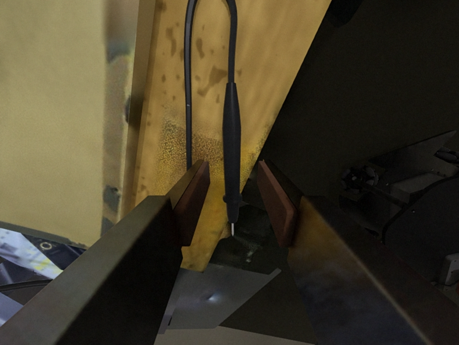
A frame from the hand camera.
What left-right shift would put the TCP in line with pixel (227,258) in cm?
left: 0.9

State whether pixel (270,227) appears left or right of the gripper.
right

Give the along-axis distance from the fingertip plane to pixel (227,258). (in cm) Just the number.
11.6

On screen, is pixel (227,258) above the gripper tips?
no

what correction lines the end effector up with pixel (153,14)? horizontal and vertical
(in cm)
left: 3.8, then up: 7.5

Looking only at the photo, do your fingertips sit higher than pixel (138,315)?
yes

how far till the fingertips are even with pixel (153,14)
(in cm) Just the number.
0.7

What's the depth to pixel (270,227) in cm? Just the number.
25.8

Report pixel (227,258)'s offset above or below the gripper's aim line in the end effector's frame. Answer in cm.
down: 25.0

